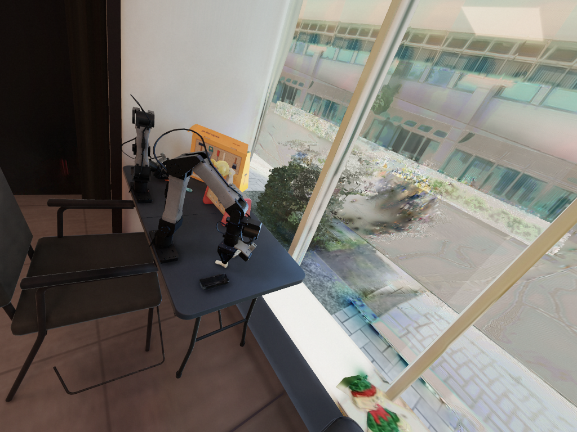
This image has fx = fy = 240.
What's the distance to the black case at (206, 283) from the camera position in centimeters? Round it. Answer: roughly 92 centimetres
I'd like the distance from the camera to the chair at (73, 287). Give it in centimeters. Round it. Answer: roughly 103 centimetres
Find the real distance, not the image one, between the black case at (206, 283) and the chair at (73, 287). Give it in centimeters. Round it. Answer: roughly 62 centimetres
